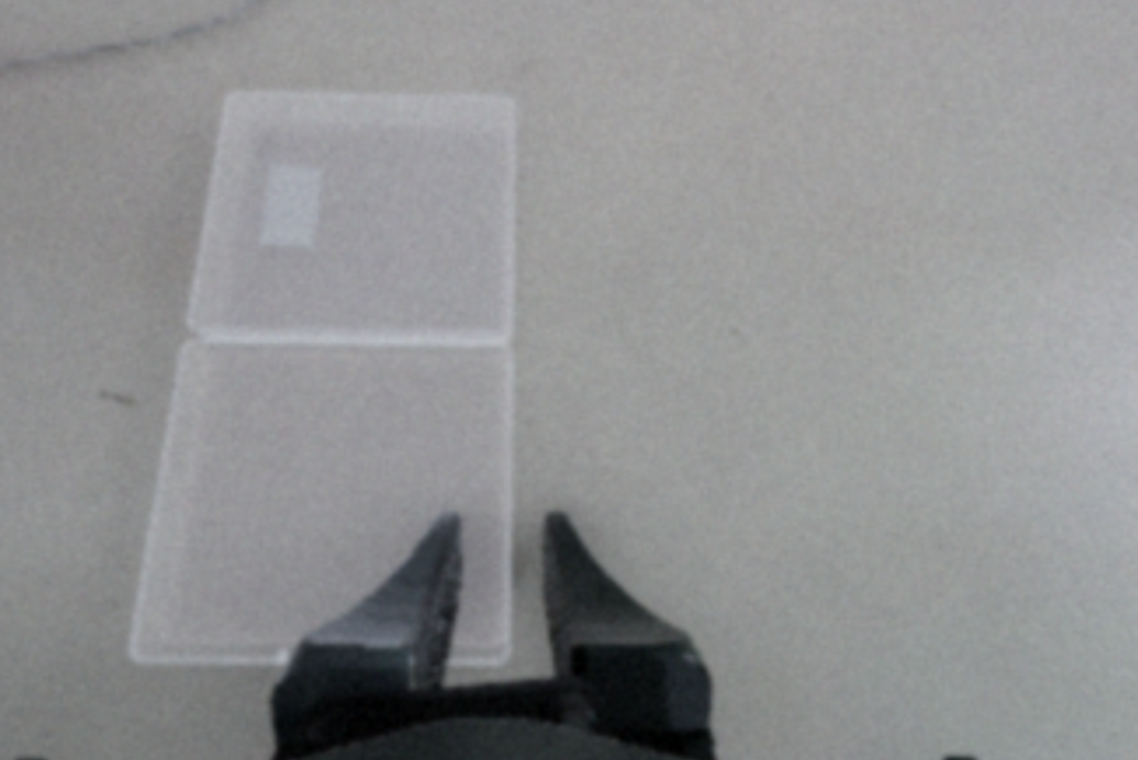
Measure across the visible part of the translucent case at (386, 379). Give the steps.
Real size ≈ 11.1 cm
Endpoints: (175, 376), (514, 381)
Size in the image = √((514 − 175)² + (381 − 376)²) = 339 px
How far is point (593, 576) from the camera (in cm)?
12.7
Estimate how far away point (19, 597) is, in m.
0.171
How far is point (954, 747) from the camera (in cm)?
16.4
